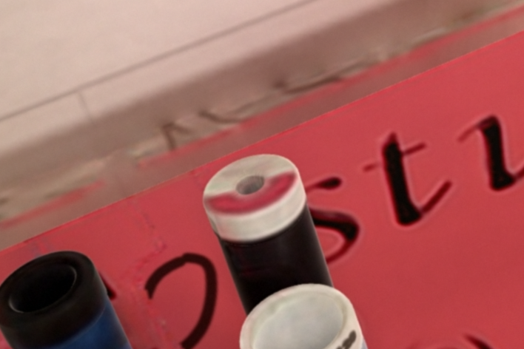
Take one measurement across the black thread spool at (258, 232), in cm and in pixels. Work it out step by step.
Real size ≈ 1.7 cm
Edge pixels: (220, 245), (310, 215)
Apparent size = √((310 − 220)² + (245 − 215)²) = 95 px
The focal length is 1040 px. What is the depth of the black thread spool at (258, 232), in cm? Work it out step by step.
Depth = focal length × real size ÷ apparent size = 1040 × 1.7 ÷ 95 = 18.6 cm
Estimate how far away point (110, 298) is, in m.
0.264
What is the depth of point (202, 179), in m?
0.299
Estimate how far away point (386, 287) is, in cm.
24.3
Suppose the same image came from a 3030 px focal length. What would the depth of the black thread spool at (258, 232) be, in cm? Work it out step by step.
Depth = focal length × real size ÷ apparent size = 3030 × 1.7 ÷ 95 = 54.2 cm
